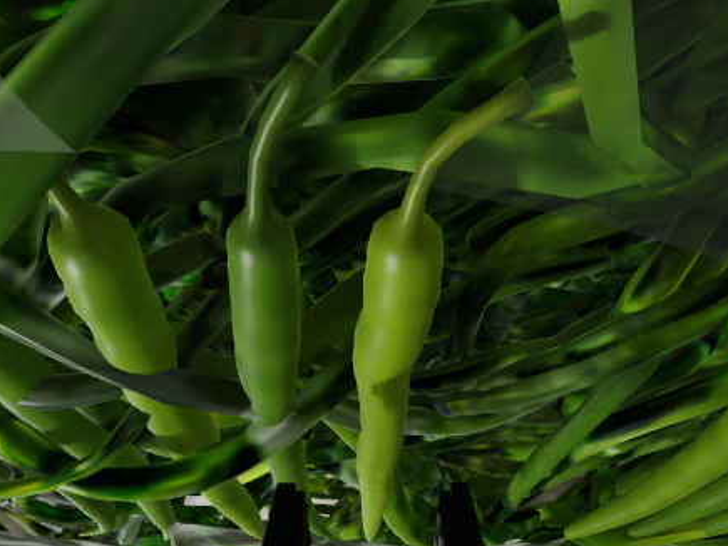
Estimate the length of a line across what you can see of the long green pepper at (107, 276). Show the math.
Real size ≈ 1.3 cm
Edges: (66, 293), (143, 262)
Size in pixels = √((143 − 66)² + (293 − 262)²) = 83 px
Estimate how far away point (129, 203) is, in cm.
9.0
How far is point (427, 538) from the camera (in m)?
0.21
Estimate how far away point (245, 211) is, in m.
0.08
